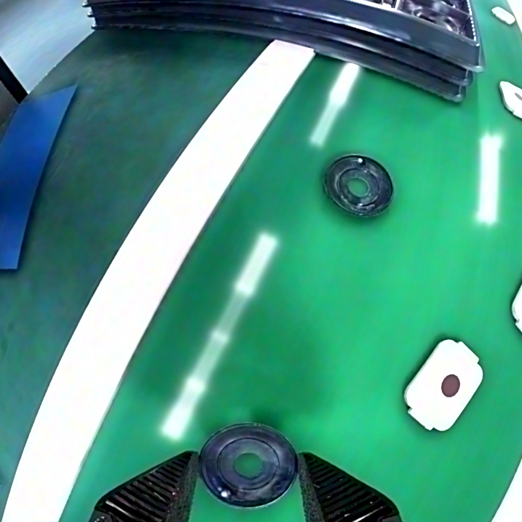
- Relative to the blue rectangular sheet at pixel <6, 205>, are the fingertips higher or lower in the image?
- Lower.
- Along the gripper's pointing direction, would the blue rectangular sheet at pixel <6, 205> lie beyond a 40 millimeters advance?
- Yes.
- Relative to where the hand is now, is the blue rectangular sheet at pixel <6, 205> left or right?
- Left.
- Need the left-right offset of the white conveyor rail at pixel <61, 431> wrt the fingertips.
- 113 millimeters left.
